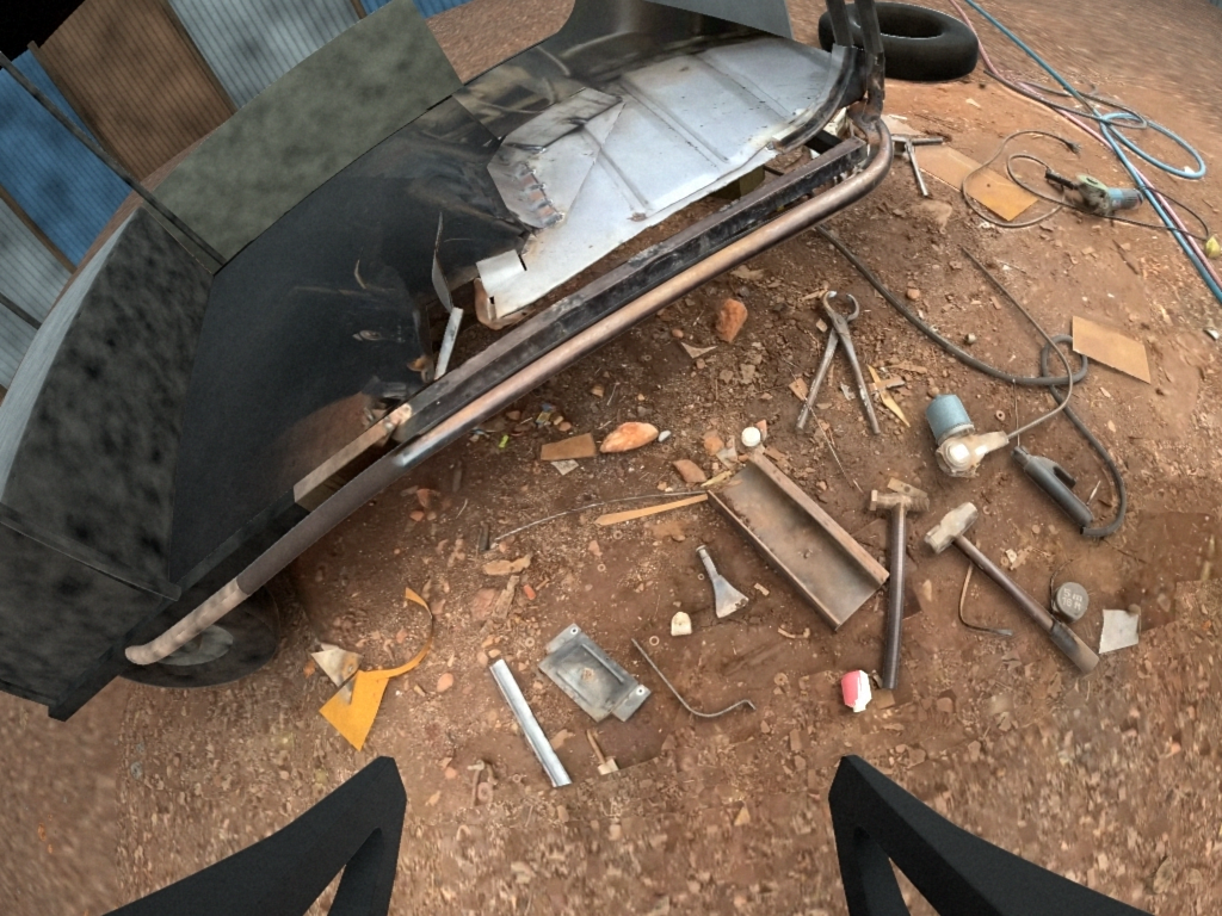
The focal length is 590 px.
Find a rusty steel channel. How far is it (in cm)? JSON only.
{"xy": [761, 505], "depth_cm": 99.7}
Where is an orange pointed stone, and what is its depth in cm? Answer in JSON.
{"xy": [645, 434], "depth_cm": 110.5}
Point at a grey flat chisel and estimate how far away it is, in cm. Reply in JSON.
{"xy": [728, 599], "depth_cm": 92.9}
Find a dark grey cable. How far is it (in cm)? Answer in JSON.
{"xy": [838, 247], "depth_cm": 125.7}
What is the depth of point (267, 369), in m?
0.892
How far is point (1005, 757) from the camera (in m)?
0.680
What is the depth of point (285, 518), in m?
0.681
